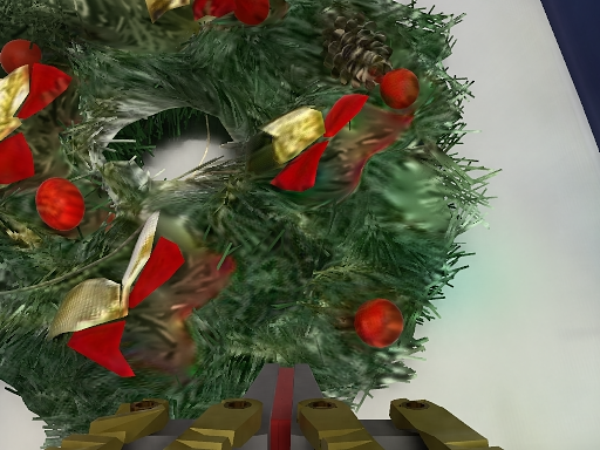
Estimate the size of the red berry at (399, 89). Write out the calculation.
Real size ≈ 2.3 cm
Edges: (399, 67), (399, 108)
Size in the image = 108 - 67 = 41 px
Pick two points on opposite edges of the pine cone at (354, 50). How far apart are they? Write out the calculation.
Real size ≈ 4.5 cm
Edges: (331, 28), (383, 79)
Size in the image = sqrt((383 - 331)^2 + (79 - 28)^2) = 73 px
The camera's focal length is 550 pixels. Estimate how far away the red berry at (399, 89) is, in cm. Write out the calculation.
Distance from the camera = focal length * real size / size in the image = 550 * 2.3 / 41 = 30.9 cm
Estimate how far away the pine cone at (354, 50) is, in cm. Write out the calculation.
Distance from the camera = focal length * real size / size in the image = 550 * 4.5 / 73 = 33.9 cm
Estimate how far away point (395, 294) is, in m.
0.273
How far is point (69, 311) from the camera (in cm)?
23.8
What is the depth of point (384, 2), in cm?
35.0
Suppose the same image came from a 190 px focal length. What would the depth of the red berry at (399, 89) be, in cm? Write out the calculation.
Distance from the camera = focal length * real size / size in the image = 190 * 2.3 / 41 = 10.7 cm
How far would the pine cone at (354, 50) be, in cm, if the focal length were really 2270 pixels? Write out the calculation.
Distance from the camera = focal length * real size / size in the image = 2270 * 4.5 / 73 = 139.9 cm
